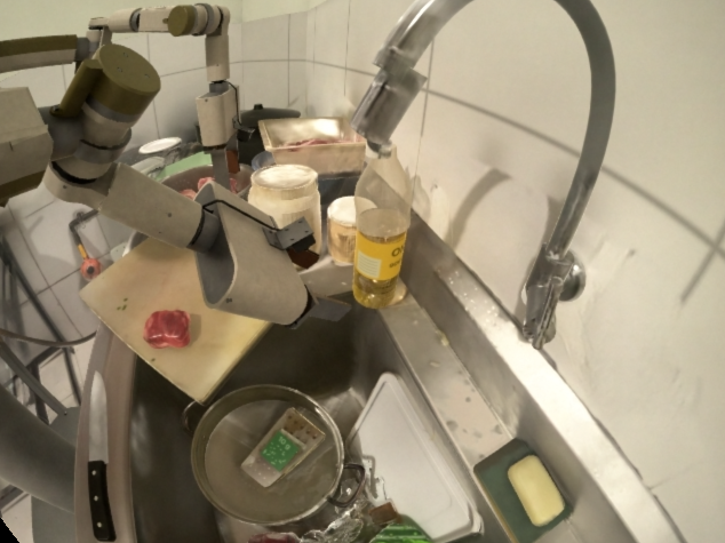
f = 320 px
Looking at the surface at (151, 174) and the surface at (276, 138), the one further back is the surface at (151, 174).
In camera coordinates, the silver kitchen knife near (95, 470) has a depth of 222mm.
The estimated depth of the white rectangular plastic lid near (399, 453) from the camera is 415mm.
The distance between the lens and the yellow oil bottle near (375, 274) is 421mm.
The nearer to the camera, of the surface at (74, 114) and the grey pan near (231, 493), is the surface at (74, 114).
Out of the surface at (492, 494) and the surface at (237, 361), the one further from the camera is the surface at (237, 361).
A straight line from the white rectangular plastic lid near (399, 453) to the yellow oil bottle near (375, 274) would be 267mm long.
